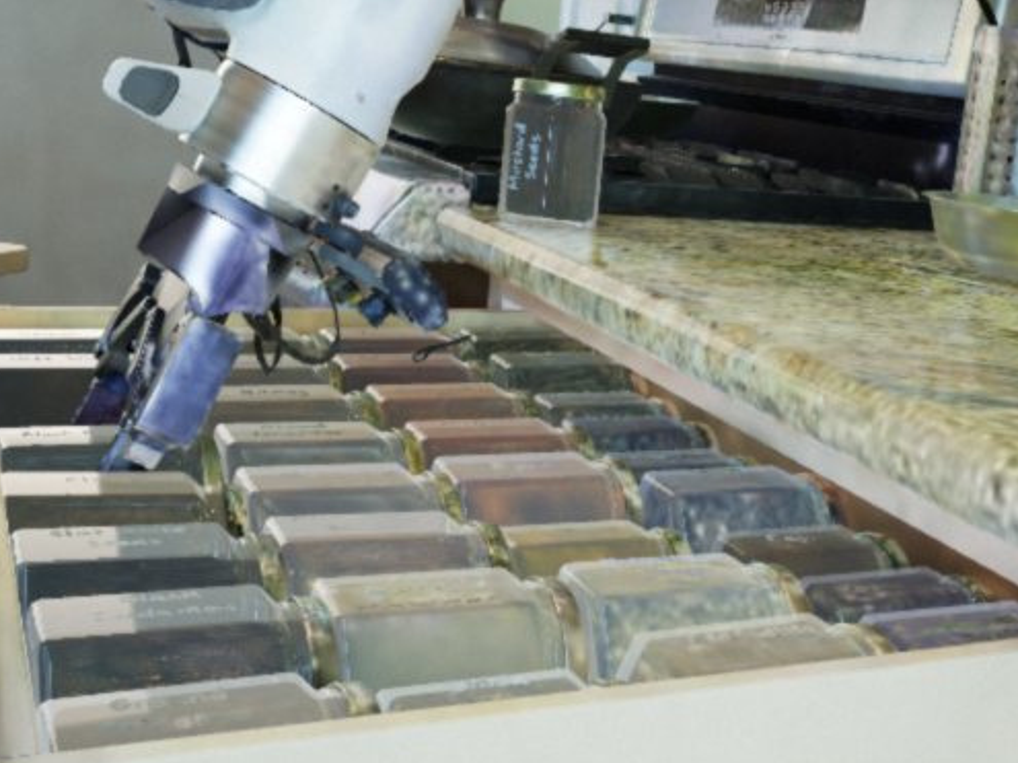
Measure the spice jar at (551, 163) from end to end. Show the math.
True span ≈ 9.2 cm
Edges: (545, 225), (558, 97)
Span in the image = √((558 − 545)² + (225 − 97)²) = 129 px
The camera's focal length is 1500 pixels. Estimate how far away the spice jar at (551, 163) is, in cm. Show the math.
Depth = focal length × true span ÷ span in the image = 1500 × 9.2 ÷ 129 = 107.0 cm
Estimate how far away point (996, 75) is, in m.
1.22
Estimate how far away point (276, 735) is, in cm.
43.2
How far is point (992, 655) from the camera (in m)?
0.54
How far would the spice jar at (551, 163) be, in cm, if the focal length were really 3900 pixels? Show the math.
Depth = focal length × true span ÷ span in the image = 3900 × 9.2 ÷ 129 = 278.1 cm
